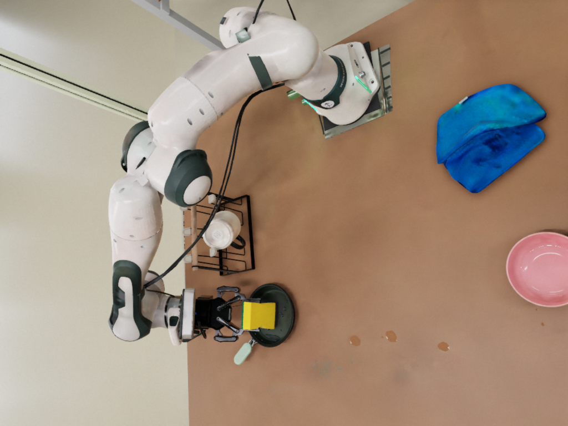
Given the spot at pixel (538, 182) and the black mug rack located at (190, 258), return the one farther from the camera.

black mug rack located at (190, 258)

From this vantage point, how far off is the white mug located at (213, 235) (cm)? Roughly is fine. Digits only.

122

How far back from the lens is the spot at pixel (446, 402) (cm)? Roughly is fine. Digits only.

95

